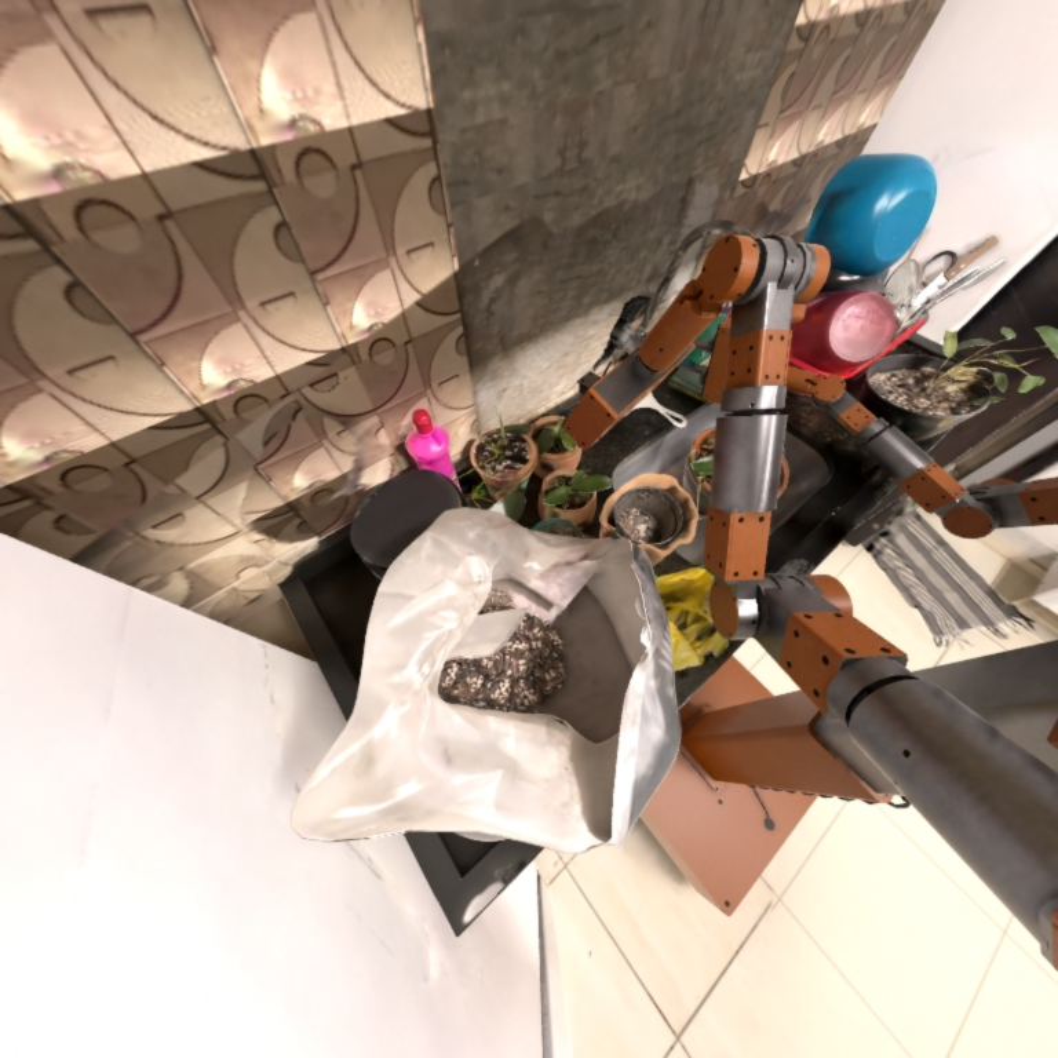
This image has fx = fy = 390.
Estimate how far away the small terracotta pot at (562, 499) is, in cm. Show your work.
Physical size ≈ 10.3 cm
Edge pixels: (540, 489), (596, 503)
Size in the image = sqrt((596 - 540)^2 + (503 - 489)^2) = 58 px
Depth = focal length * physical size / size in the image = 390 * 10.3 / 58 = 69.3 cm
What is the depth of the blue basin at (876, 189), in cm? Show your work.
Physical size ≈ 21.6 cm
Edge pixels: (825, 187), (920, 234)
Size in the image = sqrt((920 - 825)^2 + (234 - 187)^2) = 106 px
Depth = focal length * physical size / size in the image = 390 * 21.6 / 106 = 79.5 cm
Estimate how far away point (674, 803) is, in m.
1.130
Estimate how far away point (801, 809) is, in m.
1.125
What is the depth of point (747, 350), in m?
0.335
